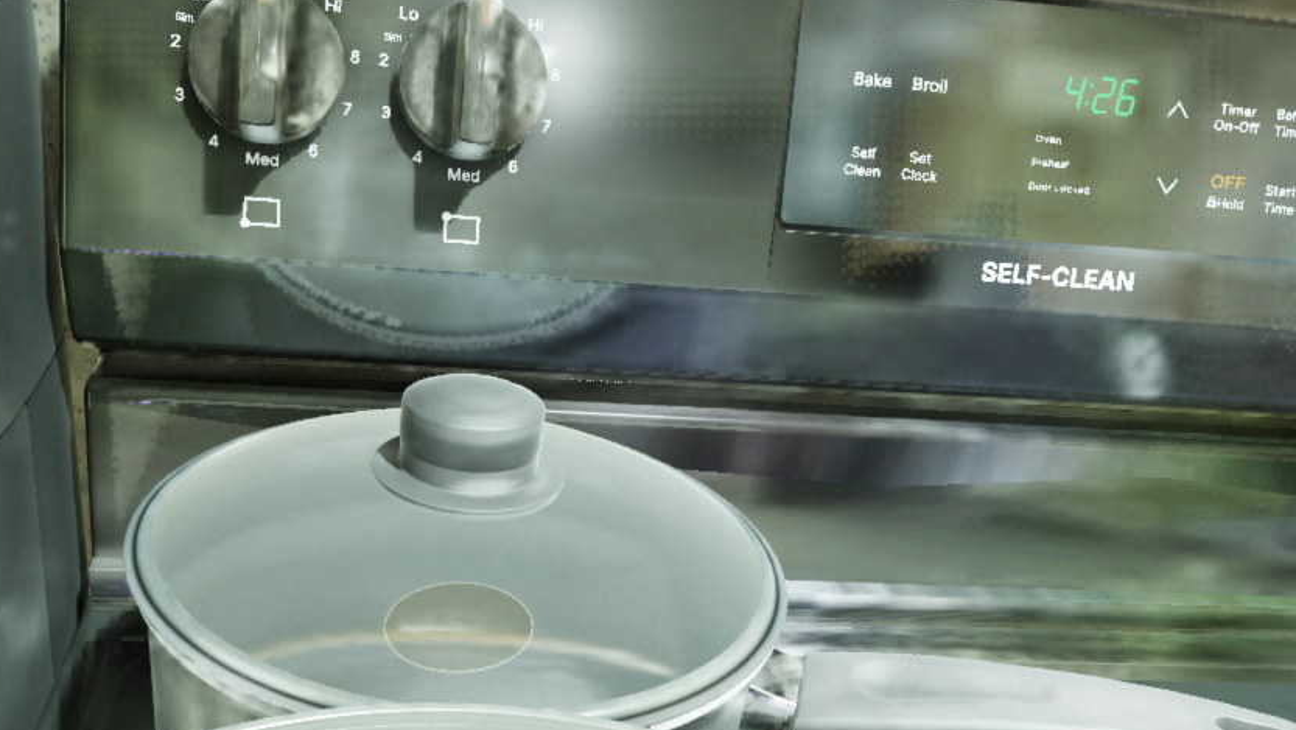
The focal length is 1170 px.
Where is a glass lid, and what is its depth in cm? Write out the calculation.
Position in the image: (535, 542)
Endpoints: (126, 531), (777, 560)
Apparent span = √((777 − 126)² + (560 − 531)²) = 652 px
Actual span ≈ 19.2 cm
Distance from the camera = focal length × actual span / apparent span = 1170 × 19.2 / 652 = 34.5 cm
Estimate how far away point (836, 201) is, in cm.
44.8
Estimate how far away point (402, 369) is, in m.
0.497
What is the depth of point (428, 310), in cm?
44.3
